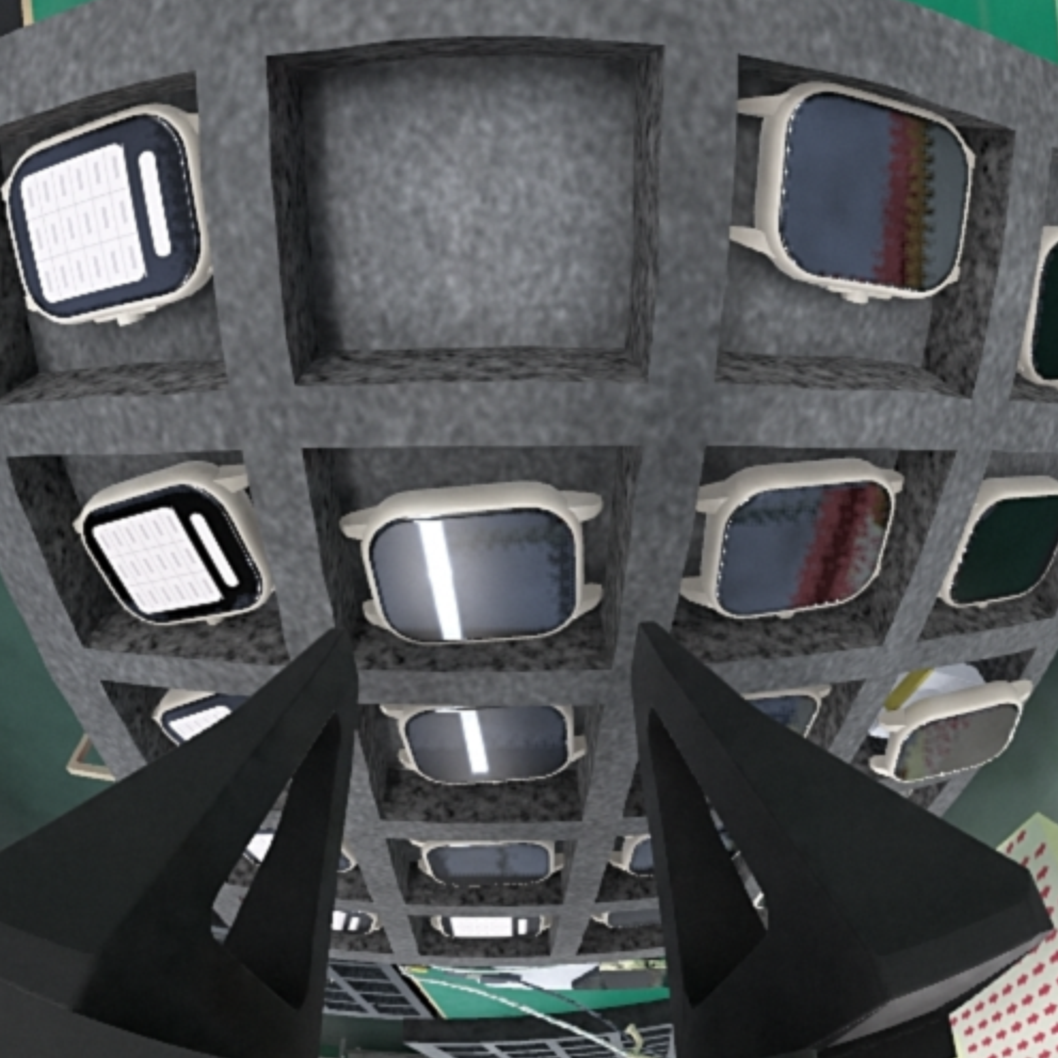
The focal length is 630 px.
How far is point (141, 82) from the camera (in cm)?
7.9
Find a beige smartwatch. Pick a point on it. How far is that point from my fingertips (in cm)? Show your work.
Where the fingertips would meet: at (493, 653), depth ≈ 10.7 cm
Beige smartwatch: at (466, 589), depth ≈ 13.6 cm
Forward = object depth - fingertip depth = 13.6 - 10.7 = 2.9 cm
Right of the fingertips ≈ -0.5 cm
Down from the fingertips ≈ -0.6 cm
Distance = √(forward² + right² + down²) = √(2.9² + (-0.5)² + (-0.6)²) = 3.0 cm
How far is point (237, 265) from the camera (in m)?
0.10
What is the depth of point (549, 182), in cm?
10.7
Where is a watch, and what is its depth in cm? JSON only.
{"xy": [203, 553], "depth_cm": 13.2}
